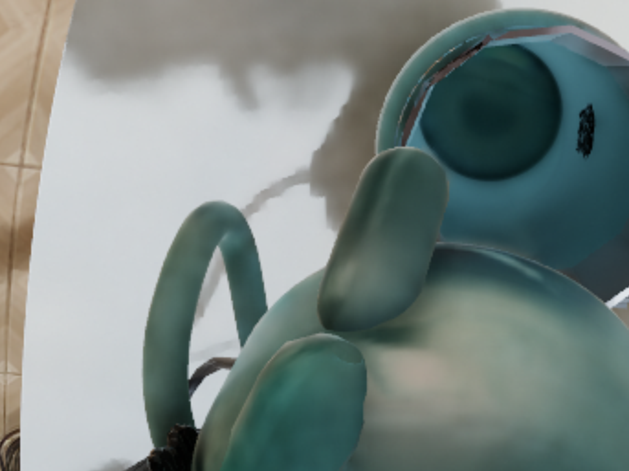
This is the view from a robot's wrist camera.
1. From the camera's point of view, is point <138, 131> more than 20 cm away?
Yes.
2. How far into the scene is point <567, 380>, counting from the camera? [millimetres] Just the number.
65
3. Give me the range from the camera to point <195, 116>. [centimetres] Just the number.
33.3
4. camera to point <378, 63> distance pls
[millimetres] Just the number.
342
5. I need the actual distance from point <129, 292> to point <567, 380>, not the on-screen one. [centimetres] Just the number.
33.4
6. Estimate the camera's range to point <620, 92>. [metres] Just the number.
0.193
